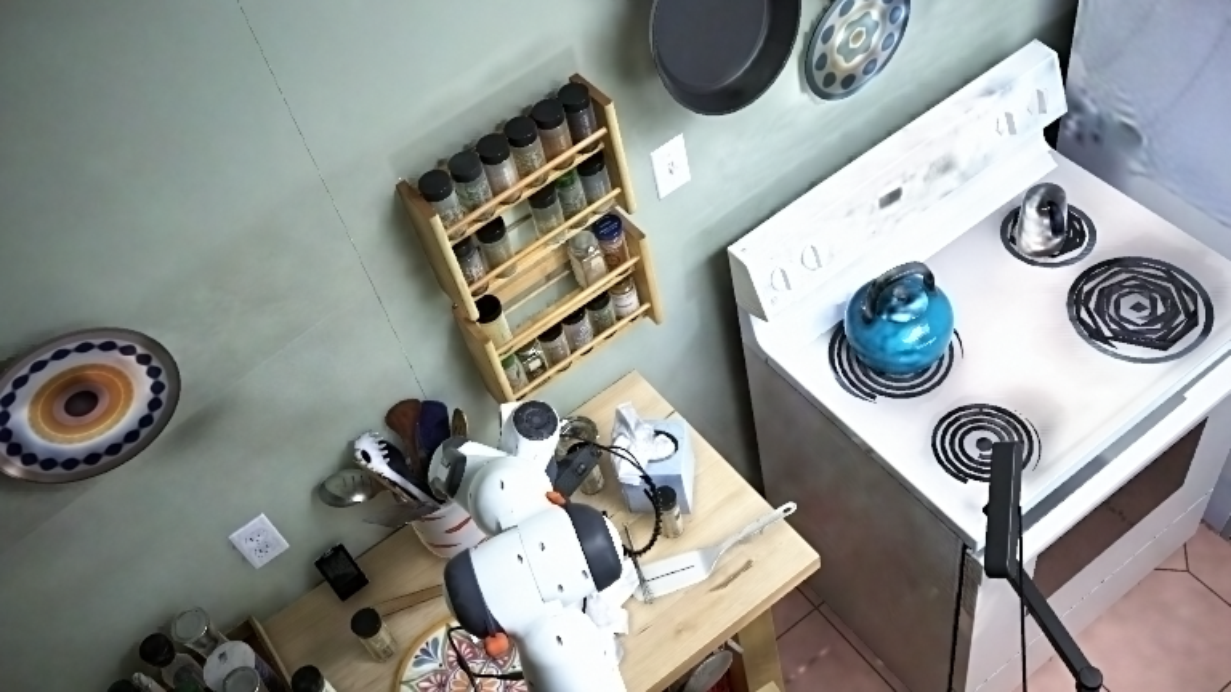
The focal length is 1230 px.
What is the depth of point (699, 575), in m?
2.094
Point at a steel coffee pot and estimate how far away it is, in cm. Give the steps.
Location: (1039, 239)
Edges: (1039, 257), (1044, 182)
Apparent size = sqrt((1044 - 1039)^2 + (257 - 182)^2) = 75 px
Real size ≈ 14.7 cm
Depth = focal length * real size / apparent size = 1230 * 14.7 / 75 = 241.1 cm
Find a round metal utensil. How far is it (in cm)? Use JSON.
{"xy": [358, 484], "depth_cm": 203.3}
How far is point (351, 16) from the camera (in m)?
1.553
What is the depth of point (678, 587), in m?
2.089
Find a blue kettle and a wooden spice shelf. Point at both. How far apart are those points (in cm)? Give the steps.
Blue kettle: pixel (912, 354), depth ≈ 220.3 cm
Wooden spice shelf: pixel (624, 193), depth ≈ 193.1 cm
Difference across the image ≈ 57.7 cm
Depth difference = 220.3 - 193.1 = 27.2 cm
Total distance = sqrt(difference across the image^2 + depth difference^2) = sqrt(57.7^2 + 27.2^2) = 63.8 cm
